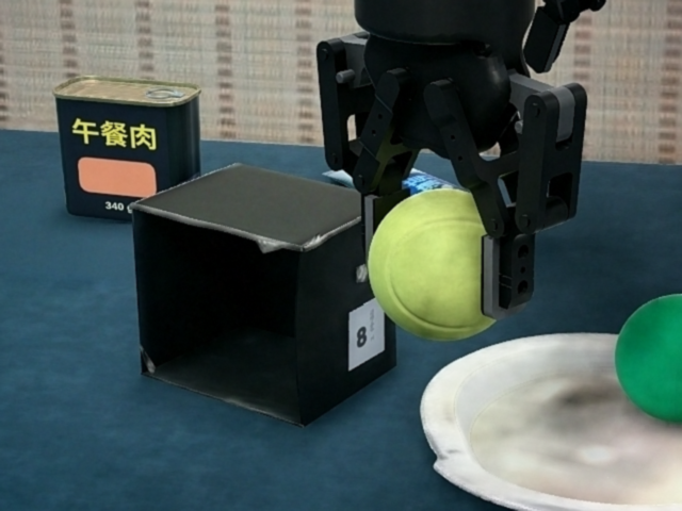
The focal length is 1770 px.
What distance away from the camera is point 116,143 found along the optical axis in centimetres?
115.0

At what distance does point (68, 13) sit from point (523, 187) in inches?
29.46

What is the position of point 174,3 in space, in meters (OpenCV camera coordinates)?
(-0.128, -0.193, 1.353)

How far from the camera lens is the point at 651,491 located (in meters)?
0.812

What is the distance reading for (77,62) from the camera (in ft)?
4.564

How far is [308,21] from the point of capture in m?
1.327

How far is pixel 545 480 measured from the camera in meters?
0.824

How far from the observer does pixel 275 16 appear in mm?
1333

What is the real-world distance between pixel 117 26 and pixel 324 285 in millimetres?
553

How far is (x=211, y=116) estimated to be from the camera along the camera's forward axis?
1.372 meters

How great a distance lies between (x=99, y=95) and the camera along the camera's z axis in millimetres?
1156

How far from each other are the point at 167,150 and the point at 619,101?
348mm

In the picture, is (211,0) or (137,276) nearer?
(137,276)

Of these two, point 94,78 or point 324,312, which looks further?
point 94,78

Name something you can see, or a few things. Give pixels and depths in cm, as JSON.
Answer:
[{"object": "tennis ball", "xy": [421, 276], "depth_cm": 74.3}, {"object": "tin can", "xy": [103, 174], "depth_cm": 116.2}, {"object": "box", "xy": [211, 290], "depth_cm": 97.7}]

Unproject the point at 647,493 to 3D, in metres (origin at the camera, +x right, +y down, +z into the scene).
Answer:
(0.140, 0.109, 0.811)

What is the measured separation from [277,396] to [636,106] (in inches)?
18.75

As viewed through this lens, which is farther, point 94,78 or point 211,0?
point 211,0
